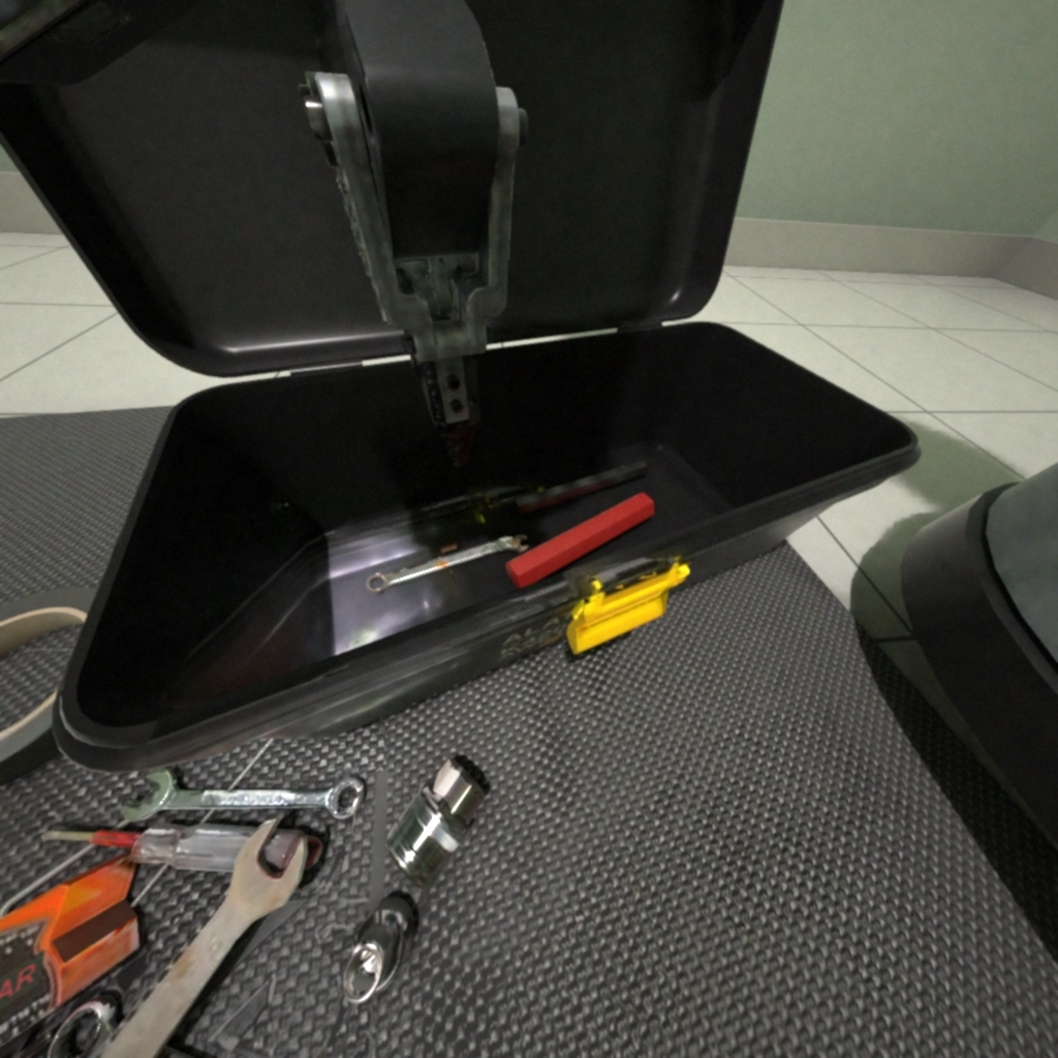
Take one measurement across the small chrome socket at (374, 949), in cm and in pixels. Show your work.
Real size ≈ 2.2 cm
Edge pixels: (354, 939), (402, 963)
Size in the image = √((402 − 354)² + (963 − 939)²) = 54 px
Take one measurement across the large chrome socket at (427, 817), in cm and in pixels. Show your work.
Real size ≈ 2.9 cm
Edge pixels: (409, 804), (460, 842)
Size in the image = √((460 − 409)² + (842 − 804)²) = 64 px
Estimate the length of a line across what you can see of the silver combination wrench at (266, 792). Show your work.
Real size ≈ 10.6 cm
Edge pixels: (147, 795), (363, 791)
Size in the image = √((363 − 147)² + (795 − 791)²) = 216 px
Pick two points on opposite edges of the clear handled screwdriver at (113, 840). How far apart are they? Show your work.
Real size ≈ 9.5 cm
Edge pixels: (41, 836), (240, 849)
Size in the image = √((240 − 41)² + (849 − 836)²) = 199 px
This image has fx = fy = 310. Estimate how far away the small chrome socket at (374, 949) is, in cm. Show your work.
Distance = focal length × real size / size in the image = 310 × 2.2 / 54 = 12.6 cm
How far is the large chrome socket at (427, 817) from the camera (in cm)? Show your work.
Distance = focal length × real size / size in the image = 310 × 2.9 / 64 = 14.0 cm
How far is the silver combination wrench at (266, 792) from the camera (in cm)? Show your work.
Distance = focal length × real size / size in the image = 310 × 10.6 / 216 = 15.2 cm
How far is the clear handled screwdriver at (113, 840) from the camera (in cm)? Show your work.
Distance = focal length × real size / size in the image = 310 × 9.5 / 199 = 14.8 cm
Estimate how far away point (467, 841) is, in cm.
16.0
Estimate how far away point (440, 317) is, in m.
0.138
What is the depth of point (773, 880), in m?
0.158
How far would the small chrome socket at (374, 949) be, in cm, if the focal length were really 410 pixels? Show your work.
Distance = focal length × real size / size in the image = 410 × 2.2 / 54 = 16.7 cm
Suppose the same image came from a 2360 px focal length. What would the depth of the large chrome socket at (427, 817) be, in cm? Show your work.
Distance = focal length × real size / size in the image = 2360 × 2.9 / 64 = 106.9 cm
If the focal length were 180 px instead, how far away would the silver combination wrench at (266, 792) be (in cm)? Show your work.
Distance = focal length × real size / size in the image = 180 × 10.6 / 216 = 8.8 cm
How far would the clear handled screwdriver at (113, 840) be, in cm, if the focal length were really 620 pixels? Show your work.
Distance = focal length × real size / size in the image = 620 × 9.5 / 199 = 29.6 cm
